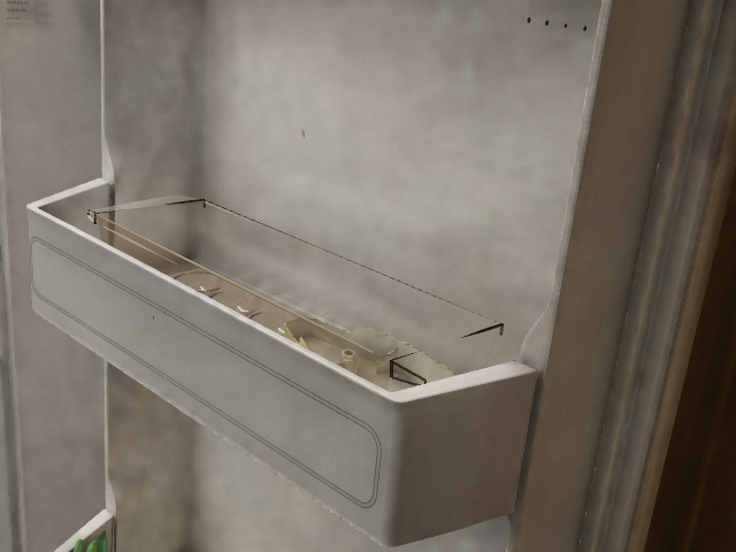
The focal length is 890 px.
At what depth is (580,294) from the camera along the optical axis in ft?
1.562

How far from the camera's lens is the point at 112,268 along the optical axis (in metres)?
0.608

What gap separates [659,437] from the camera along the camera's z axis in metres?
0.548

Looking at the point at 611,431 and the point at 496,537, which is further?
the point at 496,537

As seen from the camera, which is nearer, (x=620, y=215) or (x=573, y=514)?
(x=620, y=215)

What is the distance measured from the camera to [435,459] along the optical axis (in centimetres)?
46.4

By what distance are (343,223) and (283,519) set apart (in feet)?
0.984

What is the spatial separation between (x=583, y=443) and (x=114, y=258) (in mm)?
329

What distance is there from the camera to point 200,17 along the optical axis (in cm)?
75.5

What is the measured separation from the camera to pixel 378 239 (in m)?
0.667

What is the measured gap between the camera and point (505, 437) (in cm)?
48.2

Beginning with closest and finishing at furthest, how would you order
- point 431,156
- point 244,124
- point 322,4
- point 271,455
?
point 271,455, point 431,156, point 322,4, point 244,124

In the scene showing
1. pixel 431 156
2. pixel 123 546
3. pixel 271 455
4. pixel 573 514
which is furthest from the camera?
pixel 123 546

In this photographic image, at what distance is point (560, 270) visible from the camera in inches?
18.05

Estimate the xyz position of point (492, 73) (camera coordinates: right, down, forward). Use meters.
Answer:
(0.080, -0.130, 0.568)

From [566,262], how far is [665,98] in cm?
10.5

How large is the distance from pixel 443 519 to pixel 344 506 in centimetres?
5.4

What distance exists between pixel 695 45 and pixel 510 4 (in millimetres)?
130

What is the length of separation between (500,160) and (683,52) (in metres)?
0.143

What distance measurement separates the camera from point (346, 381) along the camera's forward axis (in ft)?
1.515

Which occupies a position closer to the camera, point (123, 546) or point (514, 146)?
point (514, 146)

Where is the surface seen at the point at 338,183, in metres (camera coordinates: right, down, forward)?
(-0.023, -0.071, 0.685)

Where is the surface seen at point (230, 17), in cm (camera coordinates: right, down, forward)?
(-11.3, -21.3, 73.3)
